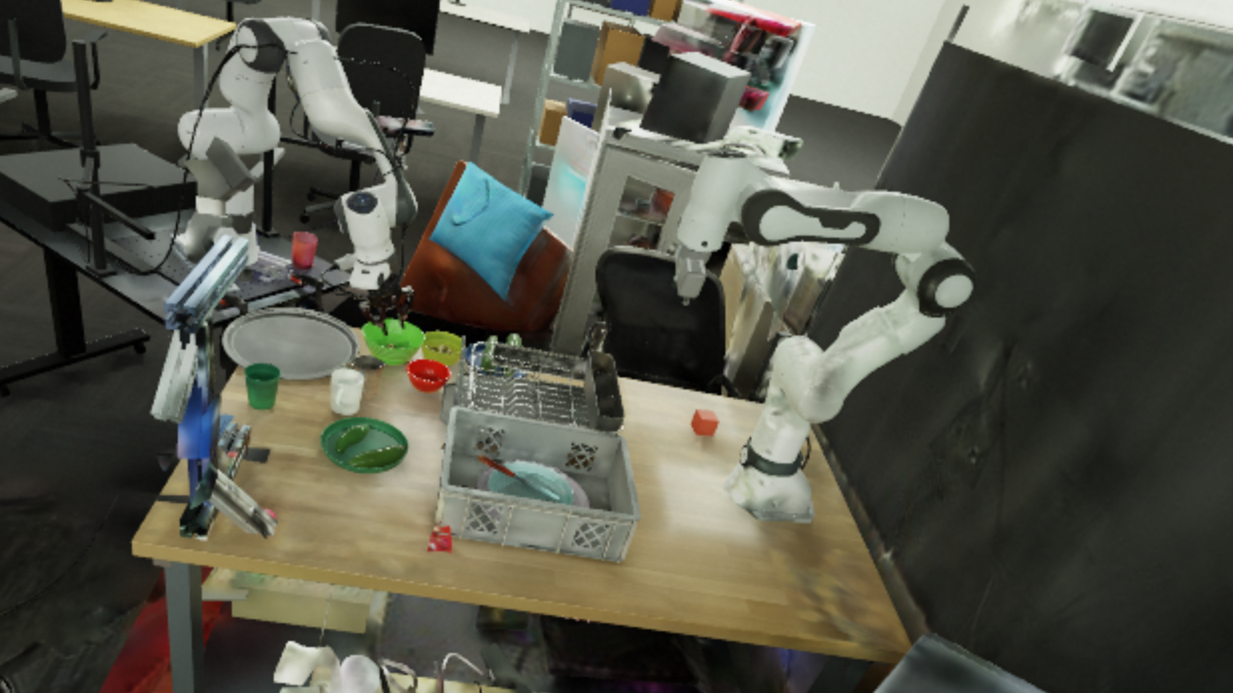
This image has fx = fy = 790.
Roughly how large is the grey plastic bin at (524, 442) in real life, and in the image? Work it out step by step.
Physical size ≈ 39.6 cm
Edge pixels: (442, 469), (639, 504)
Size in pixels = sqrt((639 - 442)^2 + (504 - 469)^2) = 200 px
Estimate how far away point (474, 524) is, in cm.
158.6
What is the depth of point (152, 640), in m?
2.085
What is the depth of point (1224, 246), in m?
1.165
